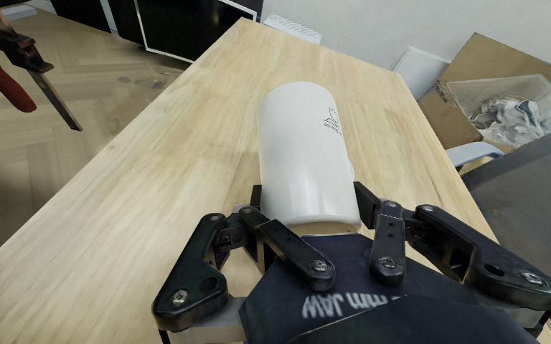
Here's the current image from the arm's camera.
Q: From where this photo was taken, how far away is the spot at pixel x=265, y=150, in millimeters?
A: 160 mm
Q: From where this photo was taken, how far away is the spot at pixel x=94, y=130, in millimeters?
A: 992 mm
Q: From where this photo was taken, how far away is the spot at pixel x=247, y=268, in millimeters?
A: 172 mm
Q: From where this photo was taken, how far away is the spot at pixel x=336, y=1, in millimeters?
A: 1209 mm
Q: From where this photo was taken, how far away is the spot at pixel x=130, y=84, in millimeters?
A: 1258 mm
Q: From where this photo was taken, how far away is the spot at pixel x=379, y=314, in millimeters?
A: 39 mm
